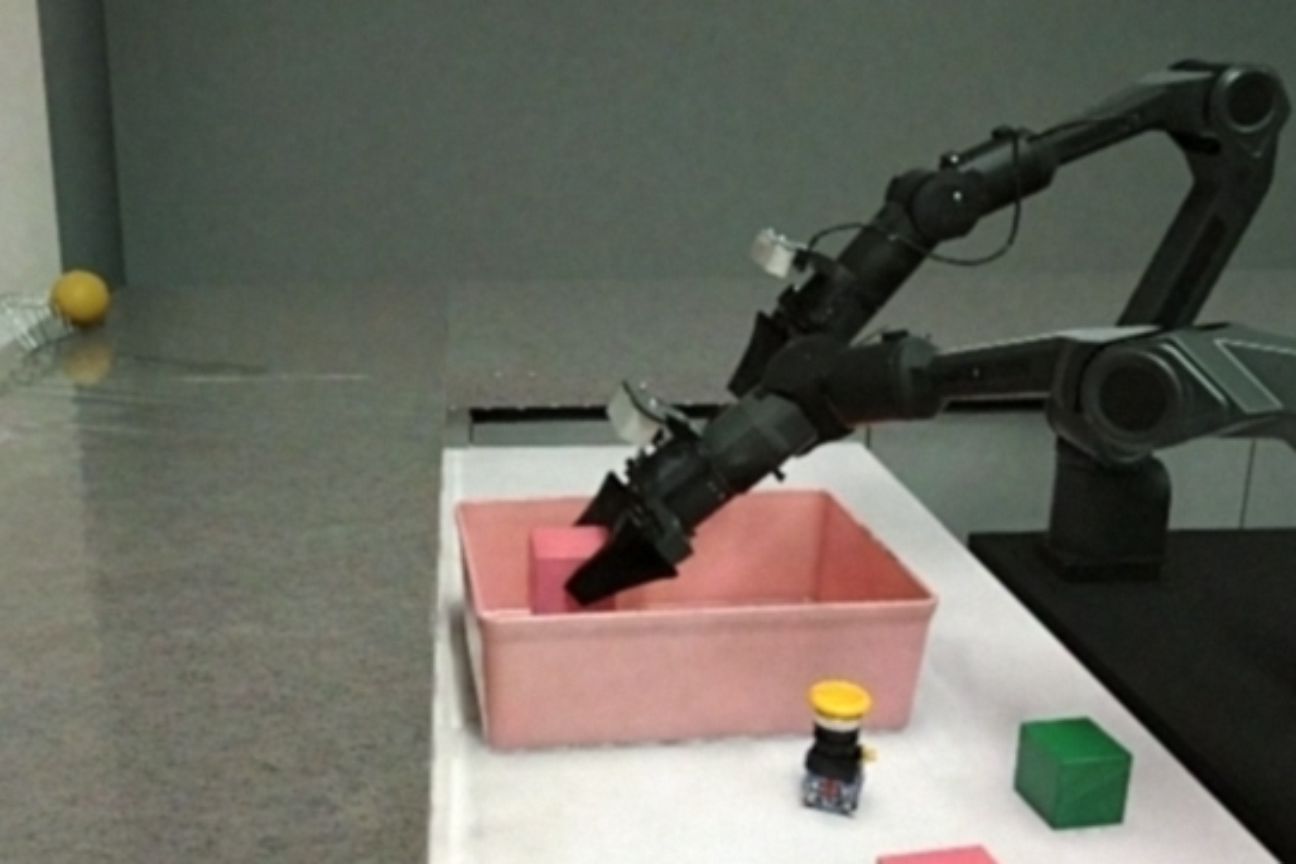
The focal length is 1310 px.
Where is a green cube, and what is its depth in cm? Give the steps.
Pixel: (1057, 750)
Edges: (1013, 773), (1130, 773)
Apparent size = 1130 − 1013 = 117 px
Physical size ≈ 6.9 cm
Distance = focal length × physical size ÷ apparent size = 1310 × 6.9 ÷ 117 = 77.3 cm
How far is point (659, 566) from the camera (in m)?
0.920
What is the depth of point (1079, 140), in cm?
107.5
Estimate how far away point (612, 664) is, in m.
0.872
